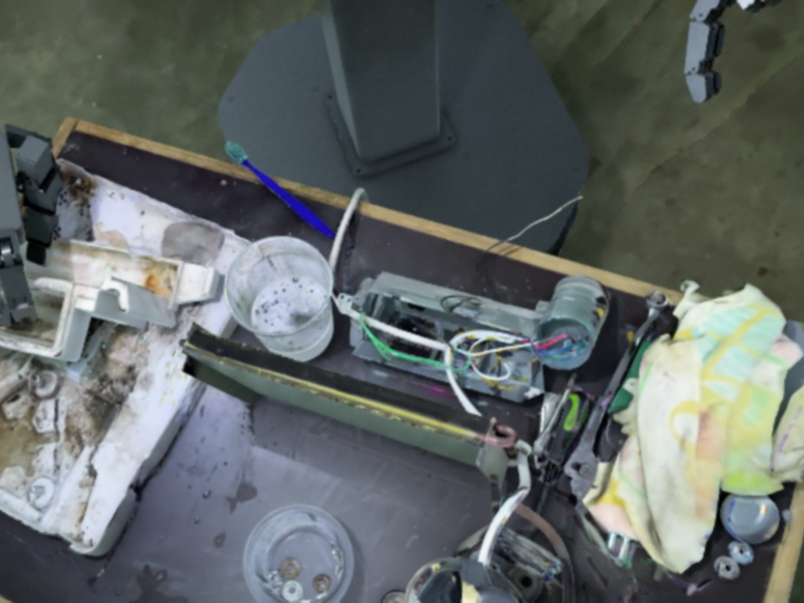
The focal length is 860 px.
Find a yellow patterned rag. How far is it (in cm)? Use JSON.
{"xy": [695, 397], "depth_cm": 80.5}
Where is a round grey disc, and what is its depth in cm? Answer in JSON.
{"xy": [761, 521], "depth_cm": 81.3}
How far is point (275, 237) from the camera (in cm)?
89.0
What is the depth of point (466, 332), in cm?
87.9
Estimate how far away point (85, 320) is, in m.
0.913
